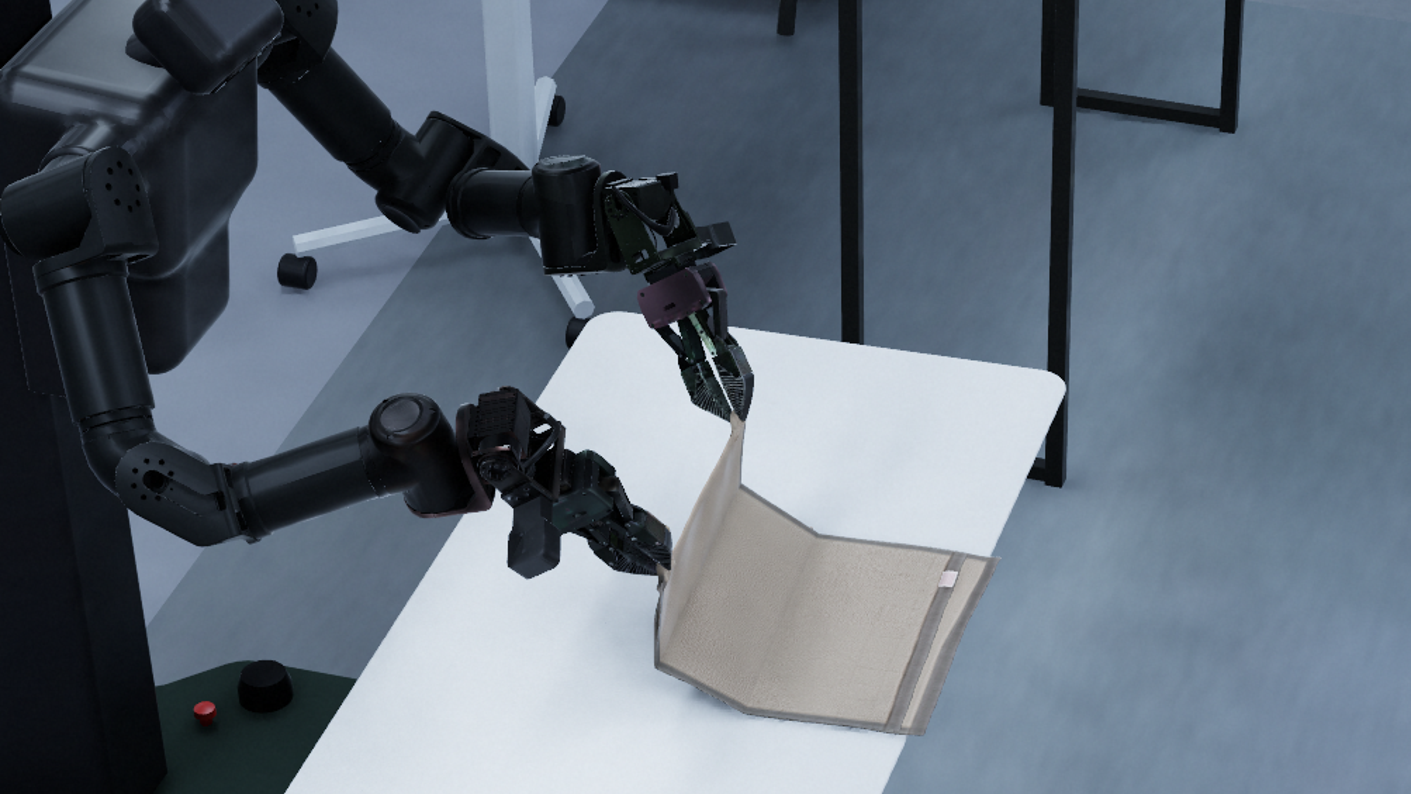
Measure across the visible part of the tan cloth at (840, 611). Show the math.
Physical span ≈ 32.0 cm
Endpoints: (681, 533), (950, 665)
Span in the image = √((950 − 681)² + (665 − 533)²) = 300 px
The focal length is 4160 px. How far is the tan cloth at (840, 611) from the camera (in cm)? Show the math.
Distance = focal length × physical span / span in the image = 4160 × 32.0 / 300 = 443.7 cm
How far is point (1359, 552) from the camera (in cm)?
599.0
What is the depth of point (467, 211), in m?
4.683
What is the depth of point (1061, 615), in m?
5.863
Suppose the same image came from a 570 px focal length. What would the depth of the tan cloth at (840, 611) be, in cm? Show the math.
Distance = focal length × physical span / span in the image = 570 × 32.0 / 300 = 60.8 cm
